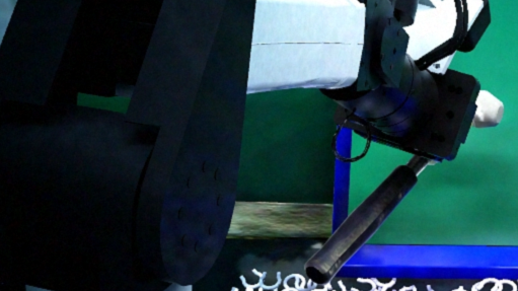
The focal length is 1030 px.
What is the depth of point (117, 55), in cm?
43.2
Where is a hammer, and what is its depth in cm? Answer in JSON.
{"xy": [403, 180], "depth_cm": 81.7}
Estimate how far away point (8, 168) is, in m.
0.394
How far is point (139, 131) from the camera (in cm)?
39.4
